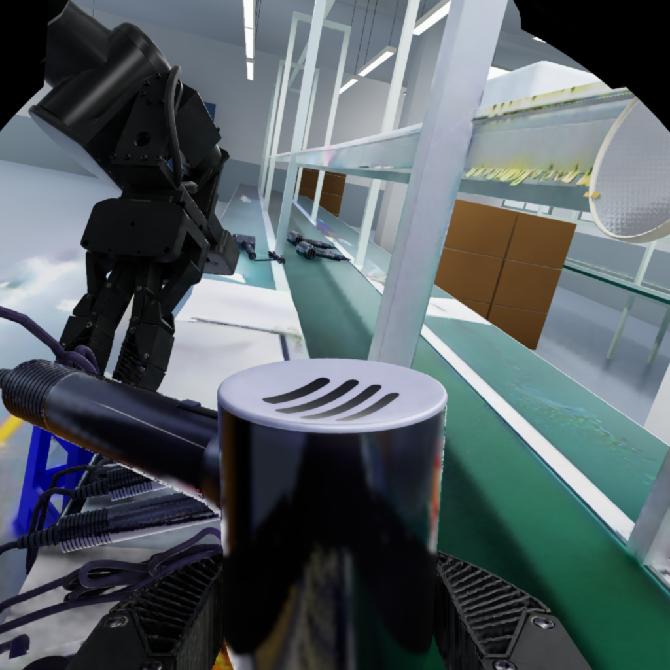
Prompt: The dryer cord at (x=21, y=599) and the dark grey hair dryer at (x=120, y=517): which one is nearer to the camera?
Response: The dryer cord is nearer the lens.

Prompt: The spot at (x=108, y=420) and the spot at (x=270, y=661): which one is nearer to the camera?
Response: The spot at (x=270, y=661) is nearer the lens.

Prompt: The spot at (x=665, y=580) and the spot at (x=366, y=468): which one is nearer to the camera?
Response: The spot at (x=366, y=468) is nearer the lens.

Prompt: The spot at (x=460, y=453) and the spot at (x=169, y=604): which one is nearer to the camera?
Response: The spot at (x=169, y=604) is nearer the lens.

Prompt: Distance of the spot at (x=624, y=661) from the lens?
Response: Its depth is about 50.8 centimetres.

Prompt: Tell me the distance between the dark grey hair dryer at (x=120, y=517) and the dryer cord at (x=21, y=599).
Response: About 9.6 centimetres apart.

